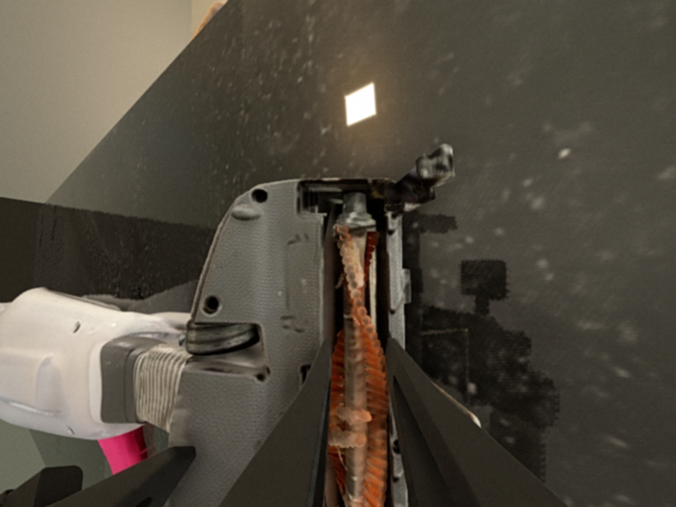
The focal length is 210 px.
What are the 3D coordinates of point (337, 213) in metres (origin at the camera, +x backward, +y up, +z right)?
(-0.139, 0.026, 0.000)

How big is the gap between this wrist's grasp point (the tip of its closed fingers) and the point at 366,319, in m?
0.014

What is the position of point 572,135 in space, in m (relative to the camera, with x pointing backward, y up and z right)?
(-0.099, 0.055, 0.110)

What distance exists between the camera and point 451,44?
12.7 cm

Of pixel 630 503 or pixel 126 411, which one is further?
pixel 126 411

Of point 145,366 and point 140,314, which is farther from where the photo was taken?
point 140,314

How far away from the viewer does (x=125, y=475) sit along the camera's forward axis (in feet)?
0.249

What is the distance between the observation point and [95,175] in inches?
19.38

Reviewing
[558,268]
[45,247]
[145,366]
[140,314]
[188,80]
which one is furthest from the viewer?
[45,247]

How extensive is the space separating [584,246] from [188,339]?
192mm

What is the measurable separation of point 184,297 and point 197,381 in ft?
0.687

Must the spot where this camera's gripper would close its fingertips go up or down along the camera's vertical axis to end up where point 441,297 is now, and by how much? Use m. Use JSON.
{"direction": "up", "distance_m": 0.019}

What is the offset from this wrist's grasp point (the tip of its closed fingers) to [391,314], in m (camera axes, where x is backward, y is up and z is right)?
(-0.003, 0.014, 0.016)

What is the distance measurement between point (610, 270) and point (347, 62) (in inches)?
7.98

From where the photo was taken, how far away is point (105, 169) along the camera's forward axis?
1.501 ft

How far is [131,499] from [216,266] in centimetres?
8.6

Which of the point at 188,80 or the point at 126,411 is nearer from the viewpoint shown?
the point at 126,411

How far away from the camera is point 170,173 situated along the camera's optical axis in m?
0.302

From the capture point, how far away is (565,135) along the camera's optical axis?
0.328 feet

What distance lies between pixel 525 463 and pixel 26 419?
0.363 meters

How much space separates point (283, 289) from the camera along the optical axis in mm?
104

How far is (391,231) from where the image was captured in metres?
0.106

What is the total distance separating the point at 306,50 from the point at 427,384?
254mm

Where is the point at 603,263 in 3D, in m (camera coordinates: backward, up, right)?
(-0.092, -0.004, 0.116)

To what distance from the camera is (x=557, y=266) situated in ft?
0.325

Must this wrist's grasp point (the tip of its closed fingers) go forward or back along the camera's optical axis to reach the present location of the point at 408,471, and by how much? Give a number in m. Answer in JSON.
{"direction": "back", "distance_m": 0.029}

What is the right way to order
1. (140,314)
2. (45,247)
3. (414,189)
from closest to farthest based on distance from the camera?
(414,189) < (140,314) < (45,247)
